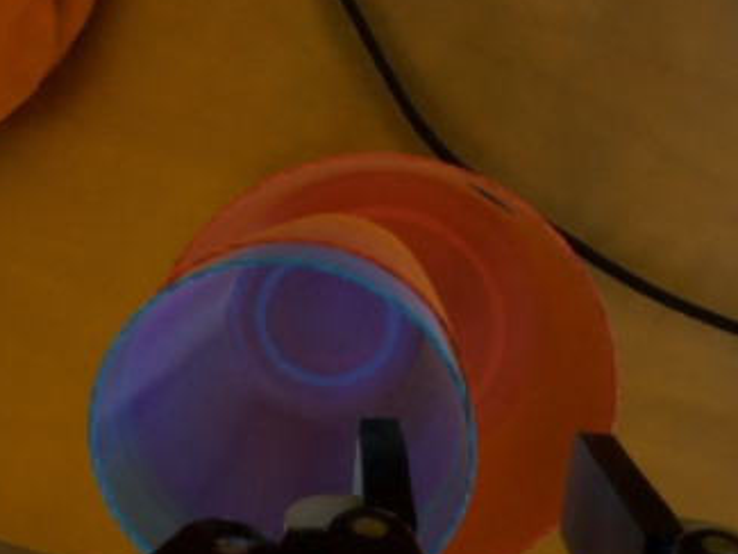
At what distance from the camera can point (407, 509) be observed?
13.3cm

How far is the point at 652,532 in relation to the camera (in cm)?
13.3

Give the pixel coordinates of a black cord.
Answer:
(614, 273)

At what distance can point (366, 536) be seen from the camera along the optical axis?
0.390 ft

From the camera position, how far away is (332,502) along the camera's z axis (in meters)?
0.138

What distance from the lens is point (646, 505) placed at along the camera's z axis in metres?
0.141

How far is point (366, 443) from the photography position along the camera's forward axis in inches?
6.04

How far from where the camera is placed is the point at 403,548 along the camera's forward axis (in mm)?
117

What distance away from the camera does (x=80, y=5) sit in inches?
9.78
